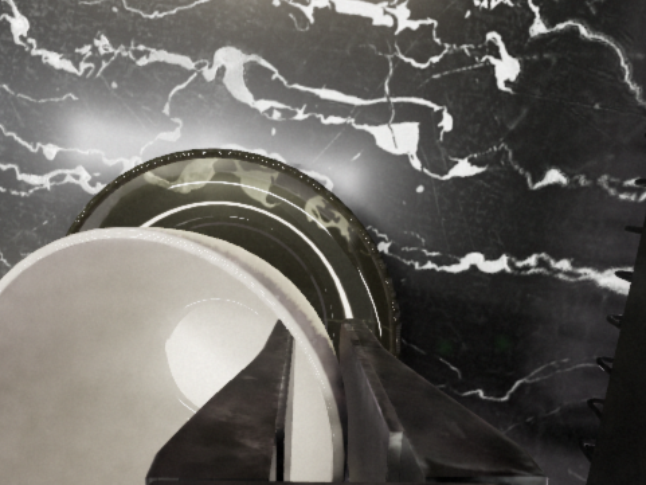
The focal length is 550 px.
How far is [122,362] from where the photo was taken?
0.654 ft

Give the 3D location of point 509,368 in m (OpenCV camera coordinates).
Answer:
(0.078, 0.053, 0.236)

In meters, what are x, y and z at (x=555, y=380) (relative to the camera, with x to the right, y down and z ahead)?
(0.096, 0.058, 0.235)

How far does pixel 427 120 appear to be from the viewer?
22.9cm

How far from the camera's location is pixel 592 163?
8.86 inches

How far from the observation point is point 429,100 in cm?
22.8

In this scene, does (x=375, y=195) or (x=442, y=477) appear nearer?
(x=442, y=477)

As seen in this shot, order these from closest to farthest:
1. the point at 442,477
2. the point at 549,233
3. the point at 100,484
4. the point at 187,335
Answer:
the point at 442,477, the point at 100,484, the point at 187,335, the point at 549,233

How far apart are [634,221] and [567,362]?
62 millimetres

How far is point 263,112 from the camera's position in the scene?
235 millimetres

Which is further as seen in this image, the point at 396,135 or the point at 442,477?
the point at 396,135

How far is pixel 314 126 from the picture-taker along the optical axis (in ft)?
0.77

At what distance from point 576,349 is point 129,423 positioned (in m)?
0.18

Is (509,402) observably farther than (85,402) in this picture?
Yes

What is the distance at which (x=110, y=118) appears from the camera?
0.794 feet

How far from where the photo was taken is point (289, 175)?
220mm

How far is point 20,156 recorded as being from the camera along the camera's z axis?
0.814ft

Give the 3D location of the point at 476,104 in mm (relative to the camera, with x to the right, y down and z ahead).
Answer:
(61, -55, 227)

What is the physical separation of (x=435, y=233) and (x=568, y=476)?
117 mm

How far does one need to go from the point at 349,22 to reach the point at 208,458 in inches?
7.41

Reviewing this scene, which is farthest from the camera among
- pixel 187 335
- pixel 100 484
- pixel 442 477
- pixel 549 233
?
pixel 549 233

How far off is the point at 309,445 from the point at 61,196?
0.16 meters

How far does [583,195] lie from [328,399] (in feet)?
0.50
